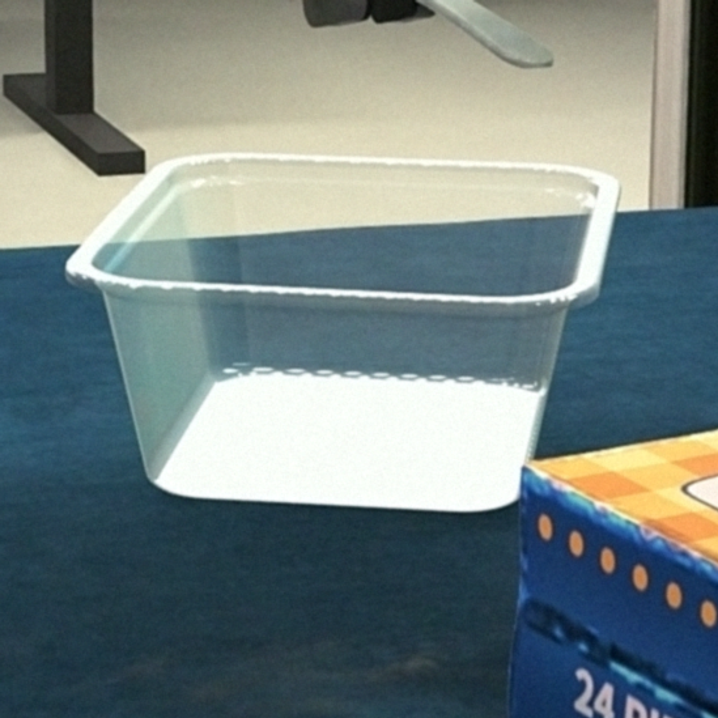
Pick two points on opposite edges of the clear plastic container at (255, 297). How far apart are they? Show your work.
Real size ≈ 10.1 cm
Edge pixels: (110, 324), (559, 340)
Size in the image = √((559 - 110)² + (340 - 324)²) = 449 px
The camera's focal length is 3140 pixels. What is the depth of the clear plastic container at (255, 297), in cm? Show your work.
Depth = focal length · real size / size in the image = 3140 · 10.1 / 449 = 70.6 cm
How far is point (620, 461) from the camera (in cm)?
57.9
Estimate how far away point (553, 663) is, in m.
0.57
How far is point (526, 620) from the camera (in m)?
0.58
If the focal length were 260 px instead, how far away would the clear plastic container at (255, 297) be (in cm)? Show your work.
Depth = focal length · real size / size in the image = 260 · 10.1 / 449 = 5.8 cm
